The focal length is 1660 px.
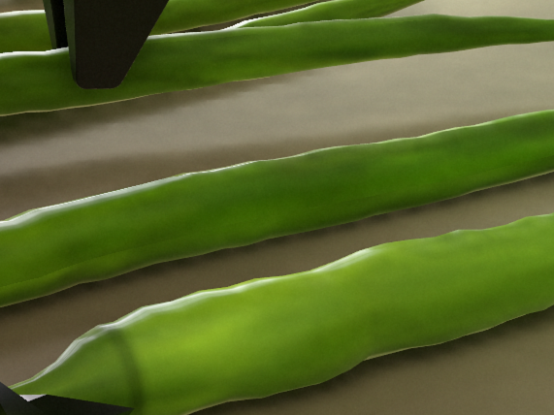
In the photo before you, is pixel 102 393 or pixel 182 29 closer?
pixel 102 393

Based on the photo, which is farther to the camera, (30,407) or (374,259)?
(374,259)

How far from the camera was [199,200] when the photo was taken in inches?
13.07

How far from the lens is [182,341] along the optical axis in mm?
270

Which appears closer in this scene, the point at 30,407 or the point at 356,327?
the point at 30,407

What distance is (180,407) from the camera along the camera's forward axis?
0.887ft

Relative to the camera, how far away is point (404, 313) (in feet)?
0.952

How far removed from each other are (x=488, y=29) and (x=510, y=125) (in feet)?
0.200

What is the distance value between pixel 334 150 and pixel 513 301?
68mm

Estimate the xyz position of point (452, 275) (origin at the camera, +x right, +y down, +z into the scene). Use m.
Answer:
(0.031, 0.012, 0.295)

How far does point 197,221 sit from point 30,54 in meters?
0.081

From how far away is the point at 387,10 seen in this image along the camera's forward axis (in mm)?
503

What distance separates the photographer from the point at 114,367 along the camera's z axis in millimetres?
263

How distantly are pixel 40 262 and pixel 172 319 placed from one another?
0.049 m

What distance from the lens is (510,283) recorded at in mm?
301

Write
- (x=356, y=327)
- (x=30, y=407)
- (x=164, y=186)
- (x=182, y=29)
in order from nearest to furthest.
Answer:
(x=30, y=407) → (x=356, y=327) → (x=164, y=186) → (x=182, y=29)

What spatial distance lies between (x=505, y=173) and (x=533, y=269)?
0.074 metres

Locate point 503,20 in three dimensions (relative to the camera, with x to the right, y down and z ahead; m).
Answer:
(0.059, -0.049, 0.434)

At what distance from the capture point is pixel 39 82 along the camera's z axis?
38.7 centimetres

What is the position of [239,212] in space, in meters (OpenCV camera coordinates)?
(-0.008, 0.001, 0.337)

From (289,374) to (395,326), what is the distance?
2.3cm

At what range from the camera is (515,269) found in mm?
301

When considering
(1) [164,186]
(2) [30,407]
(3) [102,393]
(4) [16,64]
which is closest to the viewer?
(2) [30,407]
